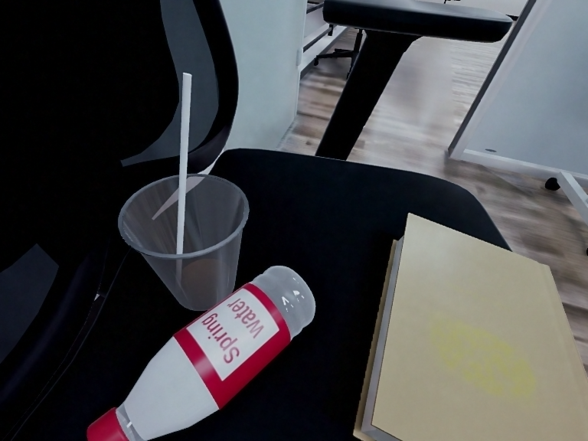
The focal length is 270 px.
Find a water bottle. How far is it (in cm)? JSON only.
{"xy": [158, 409], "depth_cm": 16.5}
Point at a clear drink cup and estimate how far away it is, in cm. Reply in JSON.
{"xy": [206, 245], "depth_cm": 28.9}
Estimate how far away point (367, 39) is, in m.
0.38
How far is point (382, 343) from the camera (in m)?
0.24
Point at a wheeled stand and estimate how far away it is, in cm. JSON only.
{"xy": [584, 207], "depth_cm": 109.3}
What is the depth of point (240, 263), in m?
0.31
